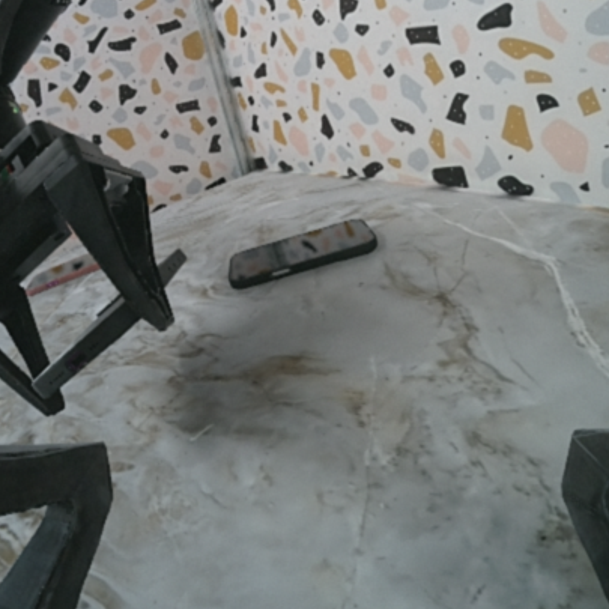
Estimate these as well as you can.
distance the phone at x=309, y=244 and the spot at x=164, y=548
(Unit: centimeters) 32.0 cm
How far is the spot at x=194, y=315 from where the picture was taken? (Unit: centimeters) 38.4 cm
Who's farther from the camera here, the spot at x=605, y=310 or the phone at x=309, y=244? the phone at x=309, y=244
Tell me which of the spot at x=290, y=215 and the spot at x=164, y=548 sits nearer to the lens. the spot at x=164, y=548
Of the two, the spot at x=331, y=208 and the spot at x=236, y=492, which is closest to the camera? the spot at x=236, y=492
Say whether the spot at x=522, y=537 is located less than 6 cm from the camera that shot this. no
